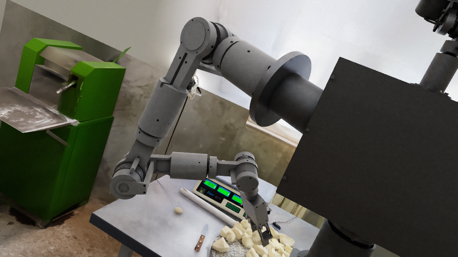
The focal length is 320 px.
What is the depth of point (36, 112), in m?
1.85
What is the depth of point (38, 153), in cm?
205.6
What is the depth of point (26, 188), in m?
2.13
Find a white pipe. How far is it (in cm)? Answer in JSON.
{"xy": [202, 204], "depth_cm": 144.4}
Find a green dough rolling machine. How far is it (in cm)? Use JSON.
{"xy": [73, 121], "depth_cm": 190.4}
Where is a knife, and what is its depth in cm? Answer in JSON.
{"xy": [201, 239], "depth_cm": 120.8}
